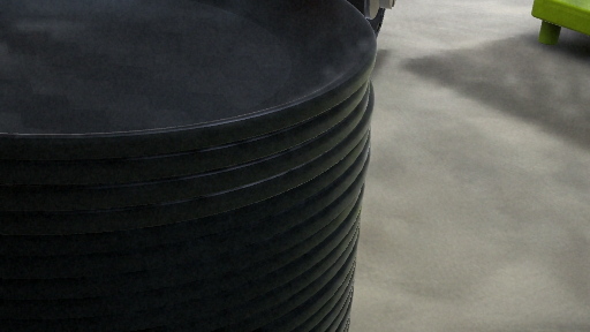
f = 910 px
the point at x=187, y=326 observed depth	31.5 cm
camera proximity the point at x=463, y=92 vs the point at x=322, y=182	the point at x=322, y=182
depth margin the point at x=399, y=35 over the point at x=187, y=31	65.9 cm
